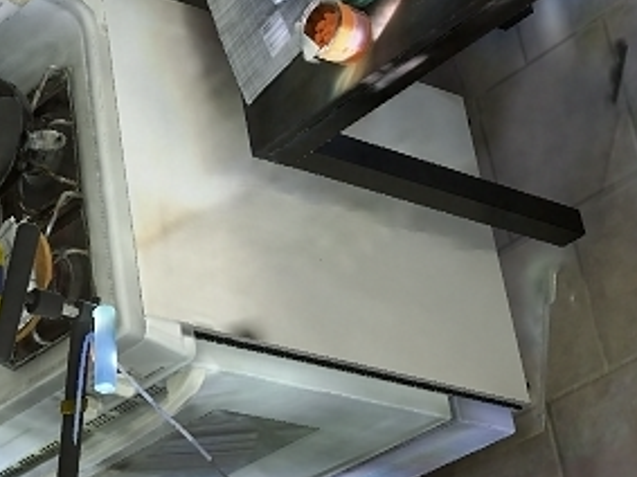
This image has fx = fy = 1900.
The distance between the camera and the black frying pan at (43, 142) comes out to 2.75 m.
Taking depth into account, the spot at (48, 64) and the black frying pan at (43, 142) are 0.28 m apart.
The actual distance between the spot at (428, 268) and the spot at (176, 59) is close to 0.58 m.
The spot at (428, 268) appears at a camera distance of 3.26 m.
Seen from the camera, the spot at (361, 345) lies at a depth of 3.04 m.
